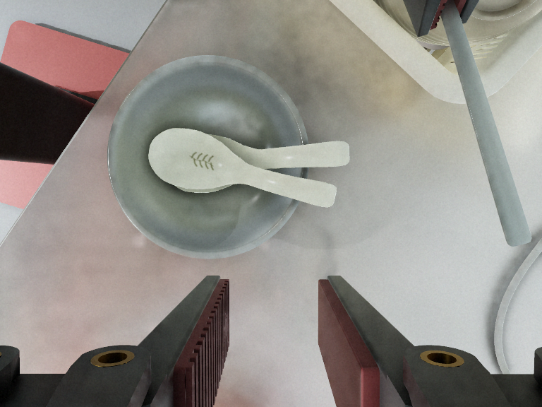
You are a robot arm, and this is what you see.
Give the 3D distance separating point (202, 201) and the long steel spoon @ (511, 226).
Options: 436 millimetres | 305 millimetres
305 millimetres
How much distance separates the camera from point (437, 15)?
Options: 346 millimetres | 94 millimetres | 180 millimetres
180 millimetres
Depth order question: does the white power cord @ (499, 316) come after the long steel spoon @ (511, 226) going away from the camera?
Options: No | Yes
Yes
